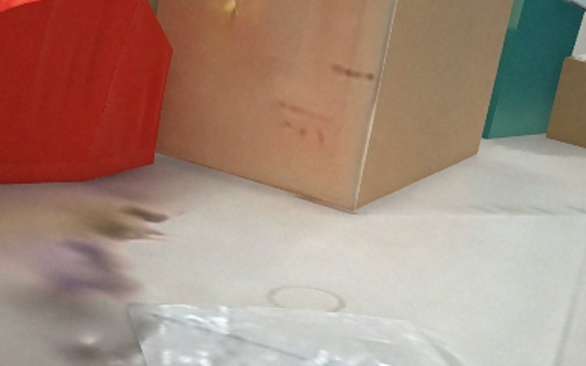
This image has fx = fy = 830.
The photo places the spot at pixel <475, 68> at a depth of 132.7 cm.
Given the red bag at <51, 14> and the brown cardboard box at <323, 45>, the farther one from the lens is the brown cardboard box.
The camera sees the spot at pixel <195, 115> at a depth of 108.1 cm.
